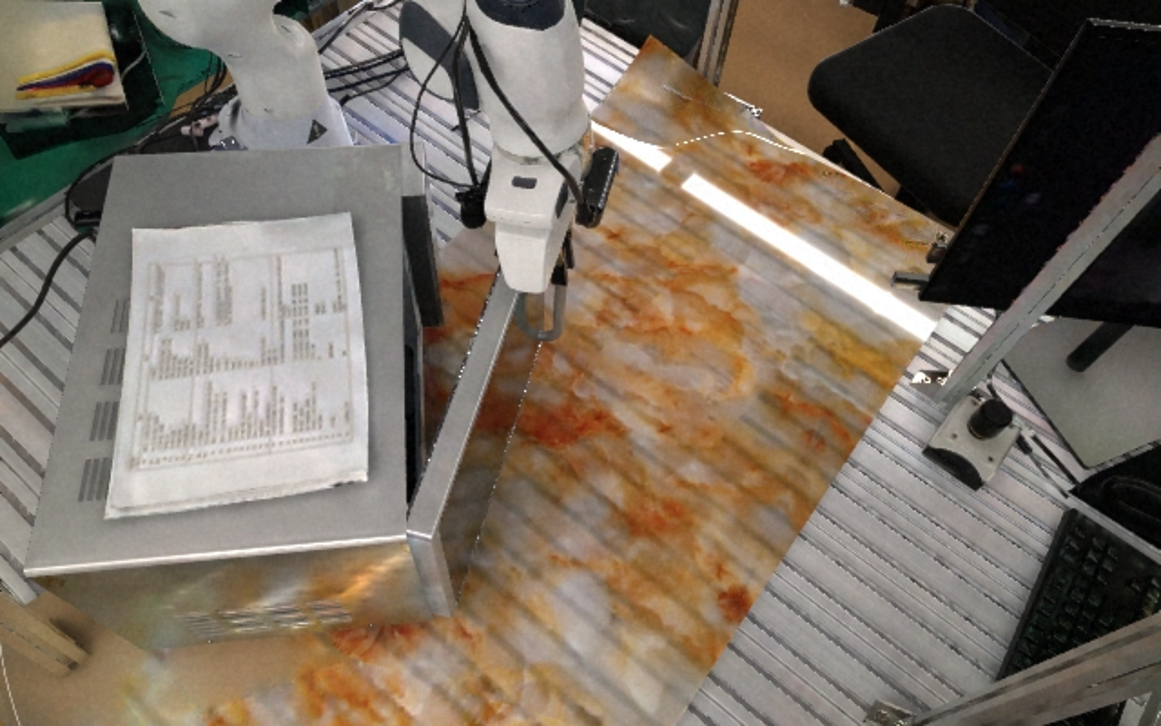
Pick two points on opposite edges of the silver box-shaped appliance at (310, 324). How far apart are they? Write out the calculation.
True span ~ 50.3 cm
Opposite edges: (266, 636), (336, 145)
Span in pixels = sqrt((336 - 266)**2 + (636 - 145)**2) = 496 px
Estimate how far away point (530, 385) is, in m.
1.089
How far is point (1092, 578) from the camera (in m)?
0.984
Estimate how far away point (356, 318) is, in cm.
79.7
